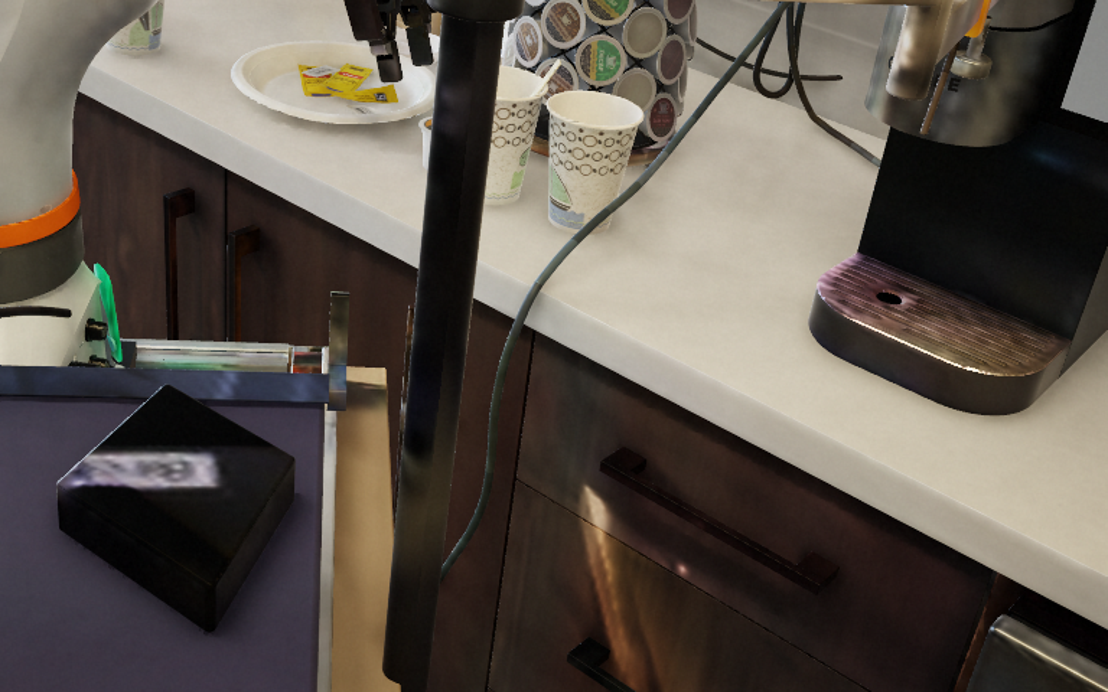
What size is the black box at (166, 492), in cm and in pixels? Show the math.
True size ≈ 10.0 cm
Opposite edges: (94, 448), (262, 552)
Size in pixels = √((262 - 94)² + (552 - 448)²) = 198 px
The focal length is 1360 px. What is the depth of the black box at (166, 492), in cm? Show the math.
Distance = focal length × true size / size in pixels = 1360 × 10.0 / 198 = 68.7 cm
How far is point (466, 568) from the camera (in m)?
1.383
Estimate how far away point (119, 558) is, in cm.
62.5
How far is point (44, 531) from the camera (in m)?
0.650
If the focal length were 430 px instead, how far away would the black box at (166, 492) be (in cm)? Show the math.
Distance = focal length × true size / size in pixels = 430 × 10.0 / 198 = 21.7 cm
